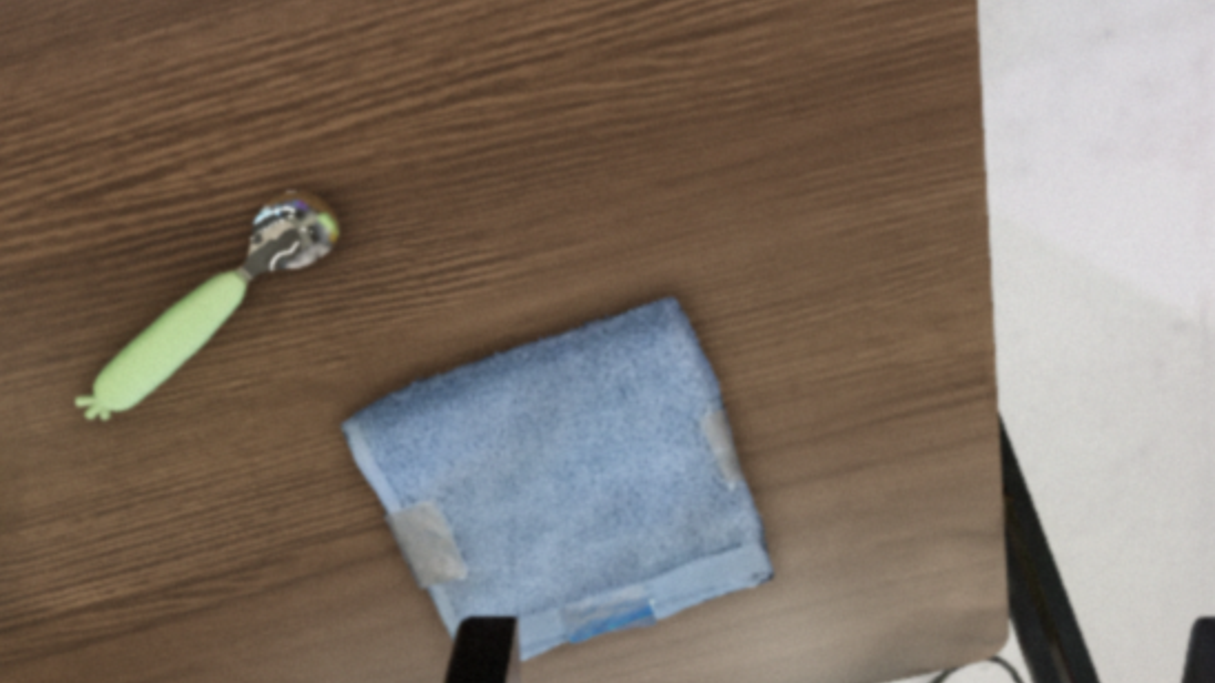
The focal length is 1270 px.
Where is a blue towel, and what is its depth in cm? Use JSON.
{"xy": [595, 500], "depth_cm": 61.5}
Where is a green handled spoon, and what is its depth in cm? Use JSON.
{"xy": [273, 240], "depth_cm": 53.8}
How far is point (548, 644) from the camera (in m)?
0.660
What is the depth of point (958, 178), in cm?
55.1
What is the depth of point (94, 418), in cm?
58.1
